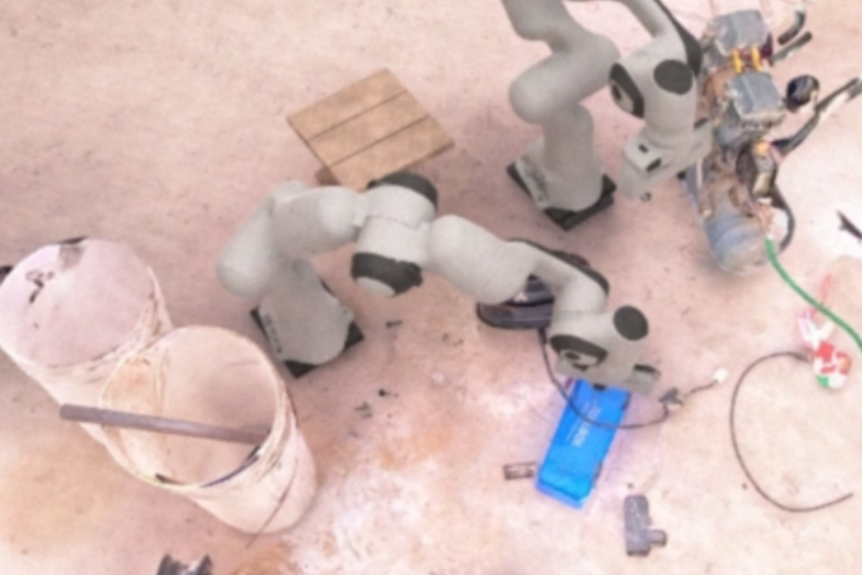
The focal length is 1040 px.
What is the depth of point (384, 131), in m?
2.256
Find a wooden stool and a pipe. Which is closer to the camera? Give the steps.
Wooden stool: pixel (382, 131), depth ≈ 225.6 cm
Pipe: pixel (110, 417), depth ≈ 173.0 cm
Comparison: 173.0 < 225.6
Answer: pipe
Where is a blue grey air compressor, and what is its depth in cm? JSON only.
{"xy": [728, 90], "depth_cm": 203.9}
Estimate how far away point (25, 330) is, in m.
1.965
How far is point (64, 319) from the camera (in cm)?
206.2
